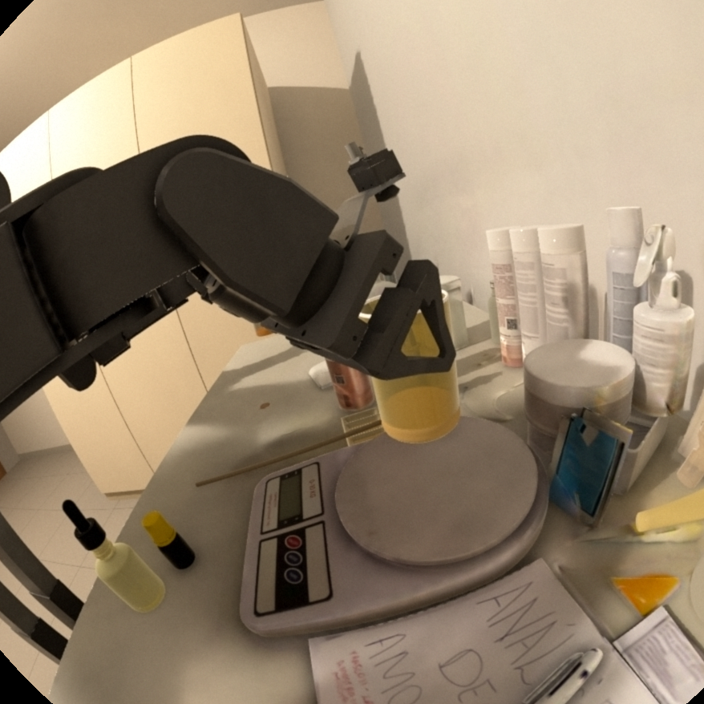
1. Depth-wise, the spot at (x=346, y=184) or the black bulb dropper seen at (x=90, y=540): which comes first?
The black bulb dropper seen at (x=90, y=540)
2. Depth-wise, the digital kitchen scale seen at (x=408, y=502) or the white ballpoint pen seen at (x=572, y=657): which comes first?
The white ballpoint pen
3. Depth-wise, the white bottle seen at (x=560, y=281) or the spot at (x=137, y=340): which comes first?
The white bottle seen at (x=560, y=281)
4. Depth-wise, the spot at (x=172, y=422) or the spot at (x=456, y=555): which comes first?
The spot at (x=456, y=555)
5. Depth-wise, the spot at (x=101, y=103) or the spot at (x=151, y=525): which comes first?
The spot at (x=151, y=525)
6. Work out how far the spot at (x=204, y=302) is from the camera's viewpoint. (in inches)
46.3 inches
